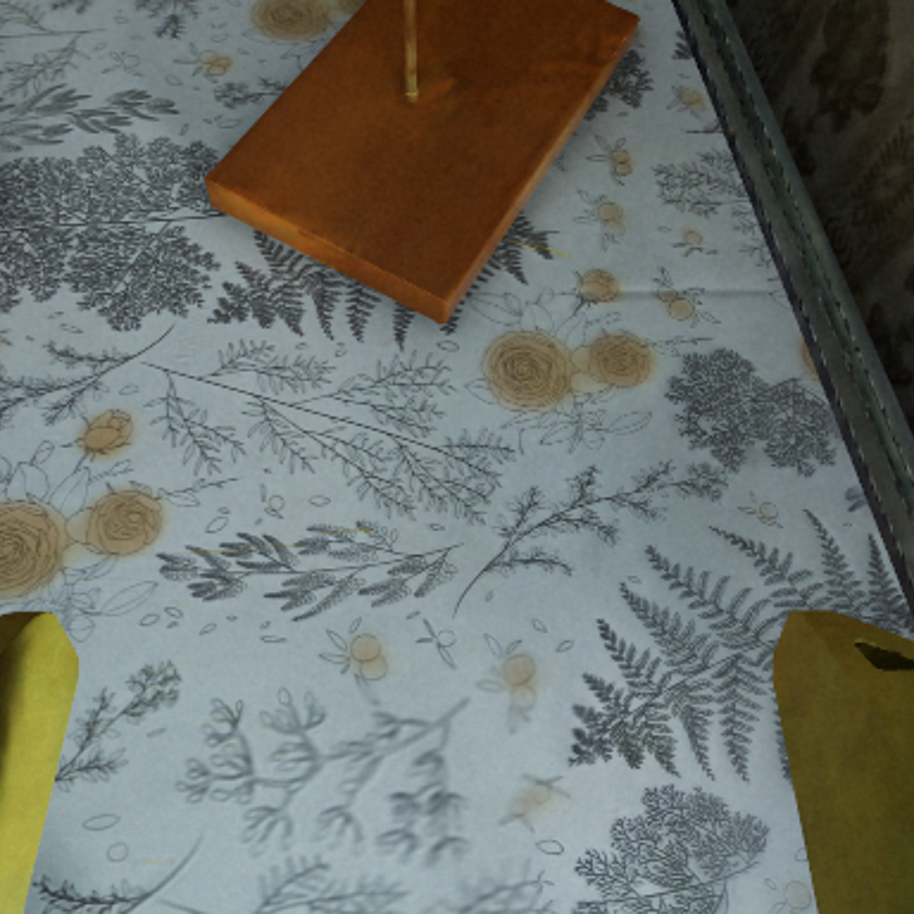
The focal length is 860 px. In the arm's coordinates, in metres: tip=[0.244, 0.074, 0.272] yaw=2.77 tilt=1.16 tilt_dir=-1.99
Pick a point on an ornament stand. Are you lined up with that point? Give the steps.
Ornament stand: at (329, 172)
Where the gripper would land, going straight down: (396, 761)
Error right in the image ≈ -0.040 m
Error up in the image ≈ 0.248 m
Image right, in the arm's axes = (cos(yaw), sin(yaw)) = (cos(2.77), sin(2.77)) = (-0.932, 0.363)
Image up, in the arm's axes = (-sin(yaw), cos(yaw)) = (-0.363, -0.932)
Move = error right * image right + error up * image up = -0.040 * (-0.932, 0.363) + 0.248 * (-0.363, -0.932) = (-0.053, -0.246) m
Target = tip + move = (0.244, 0.074) + (-0.053, -0.246) = (0.191, -0.172) m
Length of the move = sqrt((-0.053)^2 + (-0.246)^2) = 0.252 m
Lined up (within 0.02 m)? 0.252 >= 0.02, so no
